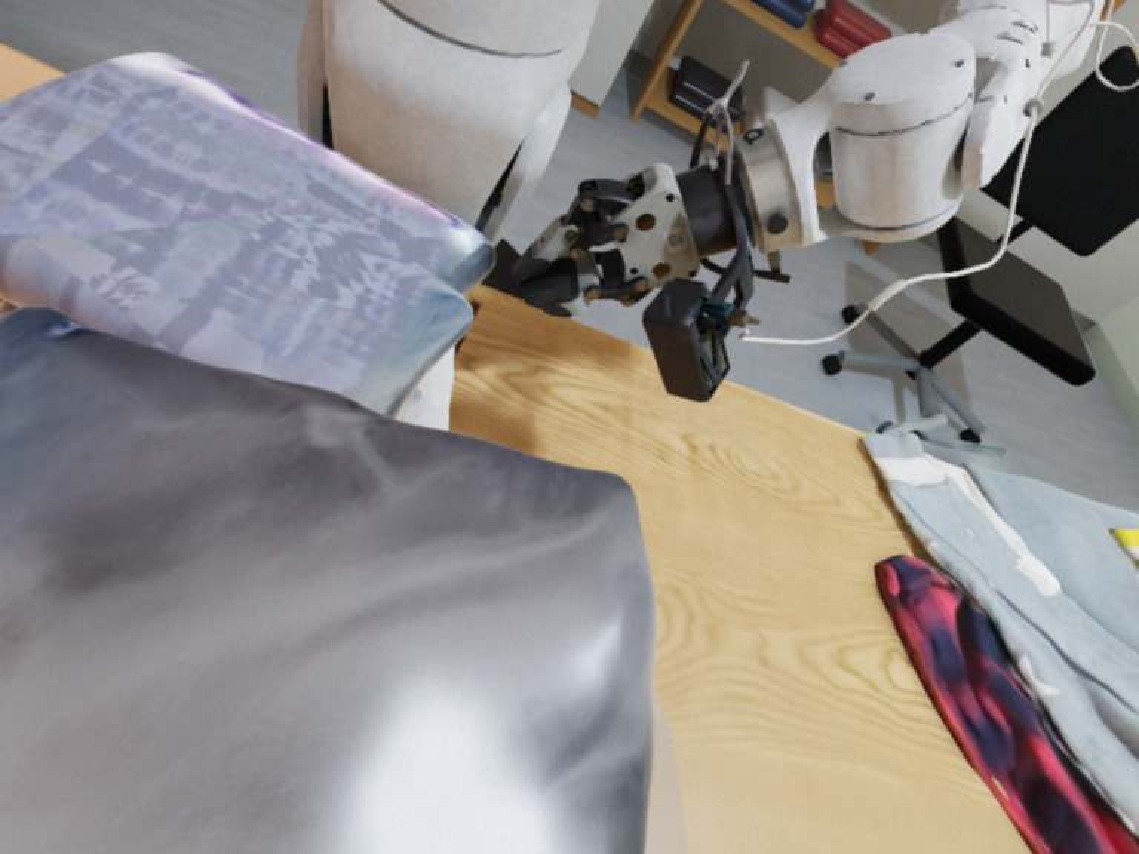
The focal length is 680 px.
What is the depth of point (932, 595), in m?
0.598
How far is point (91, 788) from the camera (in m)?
0.161
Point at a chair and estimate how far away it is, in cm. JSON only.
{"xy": [967, 298], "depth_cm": 178.1}
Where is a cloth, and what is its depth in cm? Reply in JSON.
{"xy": [1015, 543], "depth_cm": 69.6}
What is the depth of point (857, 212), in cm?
42.6
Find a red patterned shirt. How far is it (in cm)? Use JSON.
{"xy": [929, 601], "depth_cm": 59.4}
